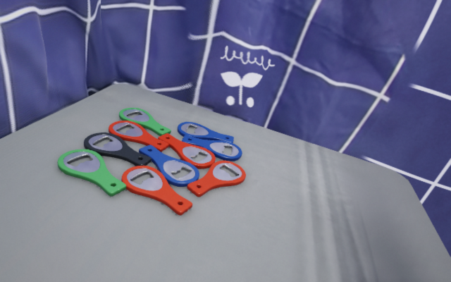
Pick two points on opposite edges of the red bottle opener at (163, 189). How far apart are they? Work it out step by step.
Physical size ≈ 9.2 cm
Opposite edges: (124, 171), (192, 203)
Size in pixels = √((192 − 124)² + (203 − 171)²) = 75 px
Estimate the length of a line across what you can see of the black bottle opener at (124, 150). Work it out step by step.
Physical size ≈ 9.4 cm
Opposite edges: (85, 138), (151, 158)
Size in pixels = √((151 − 85)² + (158 − 138)²) = 69 px
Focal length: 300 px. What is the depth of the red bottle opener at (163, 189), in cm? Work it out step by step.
Depth = focal length × physical size / size in pixels = 300 × 9.2 / 75 = 36.8 cm
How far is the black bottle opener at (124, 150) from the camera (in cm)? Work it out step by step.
Depth = focal length × physical size / size in pixels = 300 × 9.4 / 69 = 40.9 cm
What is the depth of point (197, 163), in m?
0.41
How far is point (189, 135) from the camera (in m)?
0.47
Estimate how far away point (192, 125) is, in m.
0.51
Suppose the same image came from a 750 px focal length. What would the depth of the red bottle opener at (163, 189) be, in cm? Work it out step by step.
Depth = focal length × physical size / size in pixels = 750 × 9.2 / 75 = 92.0 cm
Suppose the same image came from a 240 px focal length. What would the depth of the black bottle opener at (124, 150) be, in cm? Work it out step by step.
Depth = focal length × physical size / size in pixels = 240 × 9.4 / 69 = 32.7 cm
